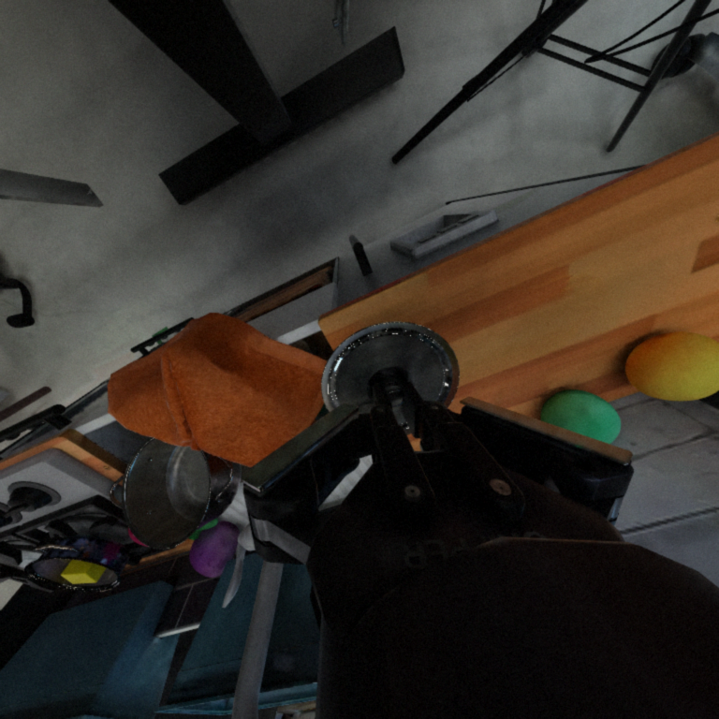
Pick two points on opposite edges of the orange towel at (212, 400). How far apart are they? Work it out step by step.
Real size ≈ 14.1 cm
Opposite edges: (197, 450), (239, 319)
Size in the image = √((239 - 197)² + (450 - 319)²) = 138 px
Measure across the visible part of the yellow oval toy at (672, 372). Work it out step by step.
Real size ≈ 6.5 cm
Opposite edges: (672, 332), (672, 400)
Size in the image = 400 - 332 = 68 px
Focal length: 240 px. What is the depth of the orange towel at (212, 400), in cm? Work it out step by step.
Depth = focal length · real size / size in the image = 240 · 14.1 / 138 = 24.5 cm
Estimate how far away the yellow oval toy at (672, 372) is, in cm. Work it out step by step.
Depth = focal length · real size / size in the image = 240 · 6.5 / 68 = 22.9 cm
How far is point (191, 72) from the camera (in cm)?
29.3
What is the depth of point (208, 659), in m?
0.249
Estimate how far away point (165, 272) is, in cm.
71.3
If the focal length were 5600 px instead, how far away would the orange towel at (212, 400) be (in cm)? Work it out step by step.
Depth = focal length · real size / size in the image = 5600 · 14.1 / 138 = 572.2 cm
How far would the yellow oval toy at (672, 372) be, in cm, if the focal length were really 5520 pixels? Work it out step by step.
Depth = focal length · real size / size in the image = 5520 · 6.5 / 68 = 527.6 cm
